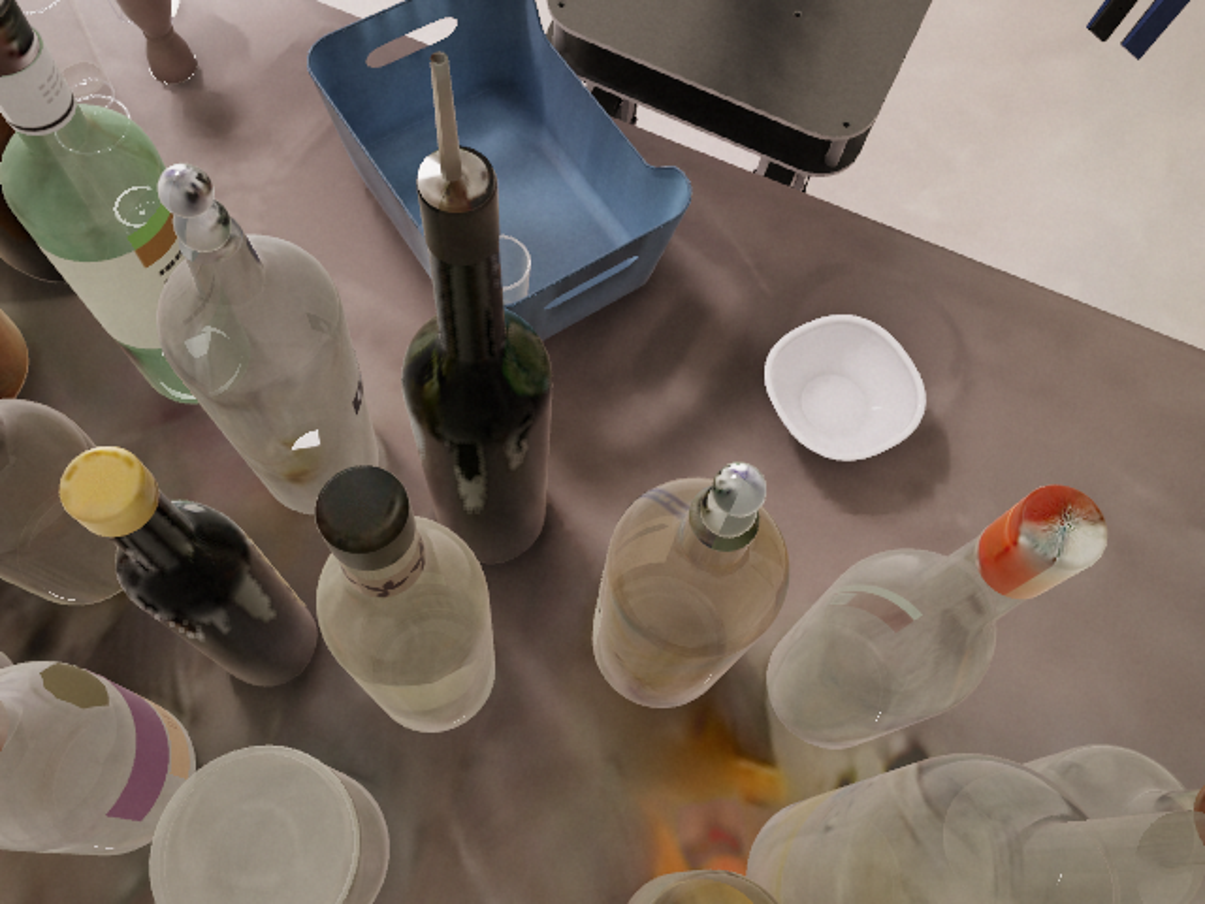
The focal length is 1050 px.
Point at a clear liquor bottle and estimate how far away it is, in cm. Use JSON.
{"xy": [253, 317], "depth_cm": 47.4}
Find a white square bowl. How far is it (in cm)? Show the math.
Position in the image: (836, 392)
Edges: (811, 320), (878, 453)
Apparent size = √((878 - 811)² + (453 - 320)²) = 149 px
True size ≈ 10.2 cm
Depth = focal length × true size / apparent size = 1050 × 10.2 / 149 = 71.9 cm
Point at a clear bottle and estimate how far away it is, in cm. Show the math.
Position in the image: (897, 628)
Edges: (833, 583), (955, 706)
Apparent size = √((955 - 833)² + (706 - 583)²) = 173 px
True size ≈ 7.8 cm
Depth = focal length × true size / apparent size = 1050 × 7.8 / 173 = 47.3 cm
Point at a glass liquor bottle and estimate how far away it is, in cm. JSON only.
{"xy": [667, 646], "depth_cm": 47.8}
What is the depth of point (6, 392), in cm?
67.3
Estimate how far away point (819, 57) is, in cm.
152.8
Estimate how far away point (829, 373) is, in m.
0.726
